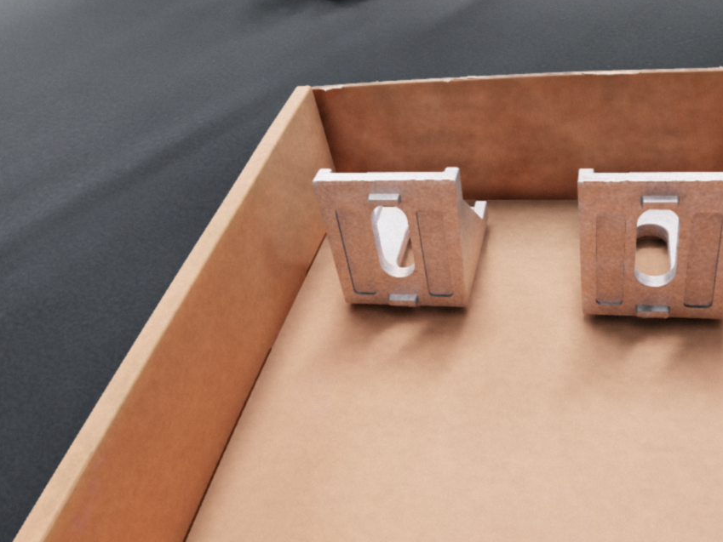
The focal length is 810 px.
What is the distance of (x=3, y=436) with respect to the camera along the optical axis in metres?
0.210

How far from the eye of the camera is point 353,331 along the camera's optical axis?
0.697 ft

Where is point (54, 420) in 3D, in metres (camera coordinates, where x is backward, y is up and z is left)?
(-0.211, -0.038, 0.078)

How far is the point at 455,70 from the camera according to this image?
0.321m

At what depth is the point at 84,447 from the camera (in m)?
0.144

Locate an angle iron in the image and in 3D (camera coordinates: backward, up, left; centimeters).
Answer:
(609,288), at (-19.3, -0.4, -6.0)

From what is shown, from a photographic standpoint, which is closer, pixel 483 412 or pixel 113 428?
pixel 113 428

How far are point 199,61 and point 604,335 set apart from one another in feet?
0.802

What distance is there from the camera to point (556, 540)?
0.512ft

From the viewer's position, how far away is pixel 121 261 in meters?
0.260

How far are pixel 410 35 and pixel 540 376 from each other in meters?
0.209

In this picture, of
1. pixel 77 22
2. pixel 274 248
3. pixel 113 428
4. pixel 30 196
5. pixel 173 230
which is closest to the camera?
pixel 113 428

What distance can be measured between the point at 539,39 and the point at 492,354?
0.589ft

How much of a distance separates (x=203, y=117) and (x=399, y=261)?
5.42 inches

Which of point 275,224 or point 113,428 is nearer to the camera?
point 113,428

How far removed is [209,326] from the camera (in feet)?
0.596

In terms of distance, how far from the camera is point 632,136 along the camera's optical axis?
224 millimetres

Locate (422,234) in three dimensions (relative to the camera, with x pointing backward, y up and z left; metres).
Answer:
(-0.198, 0.009, -0.015)
